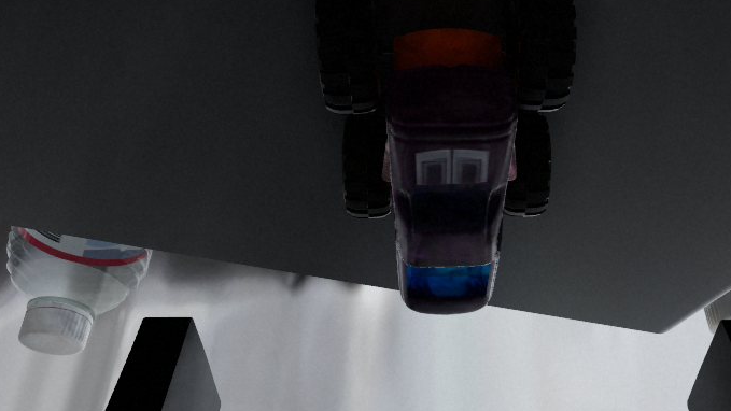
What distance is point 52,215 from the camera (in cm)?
23.7

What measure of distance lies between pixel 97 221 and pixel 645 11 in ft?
0.578

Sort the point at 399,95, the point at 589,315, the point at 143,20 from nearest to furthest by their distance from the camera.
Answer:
the point at 399,95
the point at 143,20
the point at 589,315

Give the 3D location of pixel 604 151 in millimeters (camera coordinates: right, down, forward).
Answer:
(68, -15, 197)

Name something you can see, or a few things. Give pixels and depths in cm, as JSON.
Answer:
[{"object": "toy car", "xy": [469, 159], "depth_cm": 13.9}]

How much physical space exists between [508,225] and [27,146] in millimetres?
143

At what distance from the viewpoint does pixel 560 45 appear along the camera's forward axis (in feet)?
0.451

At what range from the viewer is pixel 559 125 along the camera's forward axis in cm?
18.9

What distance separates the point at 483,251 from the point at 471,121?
3.3 centimetres

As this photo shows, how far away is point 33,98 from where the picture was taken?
7.56 inches

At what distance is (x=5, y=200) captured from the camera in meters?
0.231

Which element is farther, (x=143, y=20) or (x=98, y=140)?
(x=98, y=140)

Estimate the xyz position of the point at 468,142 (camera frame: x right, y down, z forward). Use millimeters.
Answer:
(20, -12, 135)

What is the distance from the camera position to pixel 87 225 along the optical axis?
9.49 inches

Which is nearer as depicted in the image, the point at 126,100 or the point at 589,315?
the point at 126,100

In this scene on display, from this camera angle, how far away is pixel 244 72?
0.590 ft

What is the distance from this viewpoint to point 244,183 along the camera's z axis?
21.8 centimetres
